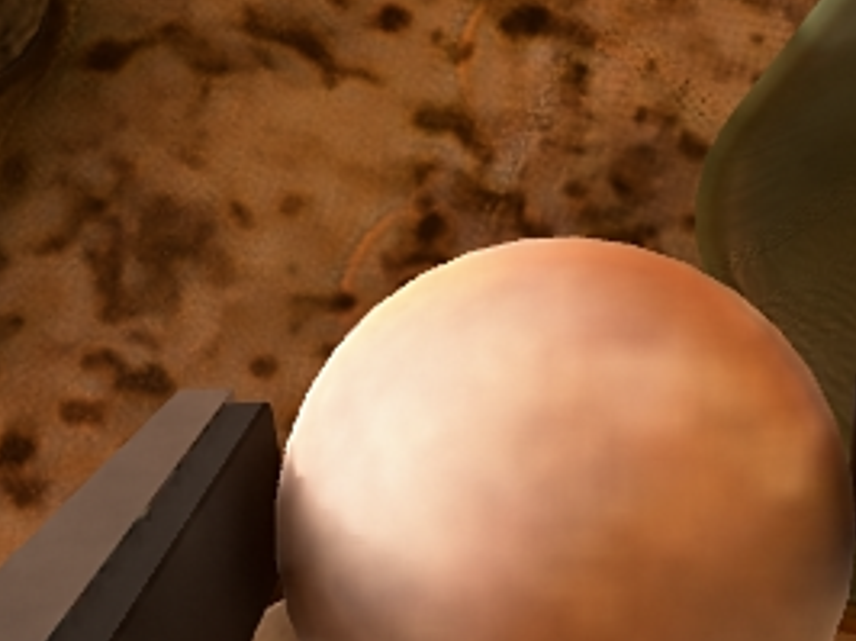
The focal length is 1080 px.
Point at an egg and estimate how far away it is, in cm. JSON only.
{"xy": [561, 478], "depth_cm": 6.0}
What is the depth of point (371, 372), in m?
0.067
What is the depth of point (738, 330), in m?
0.070
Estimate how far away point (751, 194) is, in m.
0.153
